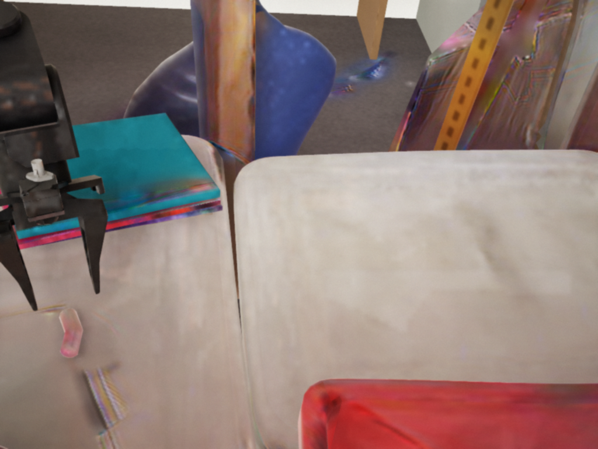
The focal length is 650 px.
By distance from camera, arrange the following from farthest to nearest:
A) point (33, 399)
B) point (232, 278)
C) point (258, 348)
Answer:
point (232, 278) > point (258, 348) > point (33, 399)

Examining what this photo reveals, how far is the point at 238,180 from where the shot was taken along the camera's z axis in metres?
0.788

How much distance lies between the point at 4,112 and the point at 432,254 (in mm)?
449

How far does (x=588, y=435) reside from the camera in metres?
0.430

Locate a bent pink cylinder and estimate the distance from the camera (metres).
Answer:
(69, 351), 0.568 metres

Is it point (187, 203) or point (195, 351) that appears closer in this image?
point (195, 351)

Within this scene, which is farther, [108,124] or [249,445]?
[108,124]

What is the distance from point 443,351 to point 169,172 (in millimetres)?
346

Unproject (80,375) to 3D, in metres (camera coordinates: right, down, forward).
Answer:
(-0.192, 0.132, 0.567)

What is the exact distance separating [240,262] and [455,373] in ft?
0.822

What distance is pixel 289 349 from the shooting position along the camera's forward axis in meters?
0.599

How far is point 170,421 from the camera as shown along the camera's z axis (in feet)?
1.773

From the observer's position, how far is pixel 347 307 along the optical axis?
649 mm

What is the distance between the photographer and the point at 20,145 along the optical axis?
20.09 inches

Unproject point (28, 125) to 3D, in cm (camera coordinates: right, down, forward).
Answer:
(-22.4, -8.2, 53.6)

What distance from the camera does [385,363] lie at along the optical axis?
0.603 metres

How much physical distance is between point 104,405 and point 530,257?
1.556ft

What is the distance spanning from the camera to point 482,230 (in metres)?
0.750
